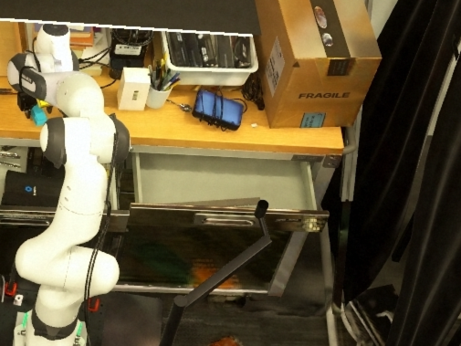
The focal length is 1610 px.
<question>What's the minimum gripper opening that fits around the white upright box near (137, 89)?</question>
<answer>Somewhere near 0.09 metres.</answer>
